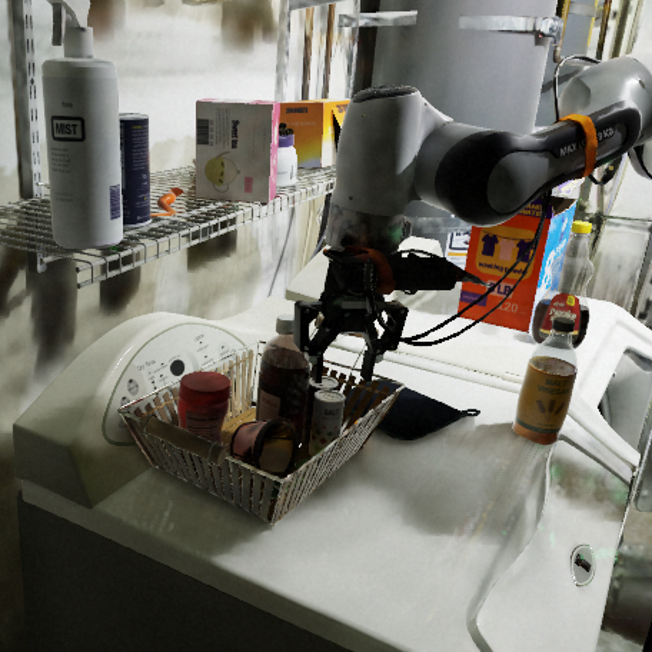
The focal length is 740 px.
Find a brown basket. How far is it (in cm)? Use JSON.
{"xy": [209, 452], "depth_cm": 77.9}
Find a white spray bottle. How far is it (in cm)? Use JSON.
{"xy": [90, 169], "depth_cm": 80.5}
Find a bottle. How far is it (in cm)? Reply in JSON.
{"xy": [534, 403], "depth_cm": 108.8}
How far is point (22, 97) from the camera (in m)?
1.087
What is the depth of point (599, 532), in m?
1.007
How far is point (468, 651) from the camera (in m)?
0.729
